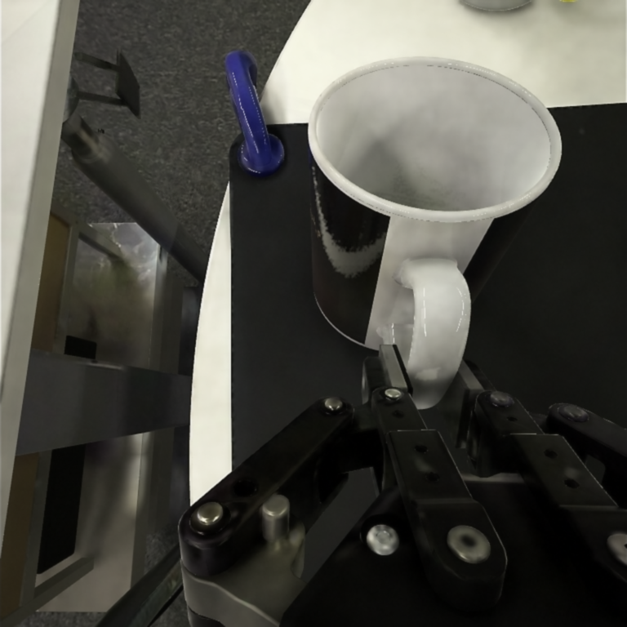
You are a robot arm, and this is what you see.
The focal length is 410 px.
depth of the black-white cup @ (387,147)	7.8 in
pixel (507,107) z-depth	6.3 in
dist the black-white cup @ (387,147) to pixel (362,4)	6.8 in
pixel (362,4) depth from viewpoint	11.6 in
pixel (365,282) z-depth	6.4 in
camera range to pixel (431,376)	5.3 in
pixel (68,15) to pixel (557,424) straight line	15.1 in
viewer distance to pixel (507,113)	6.4 in
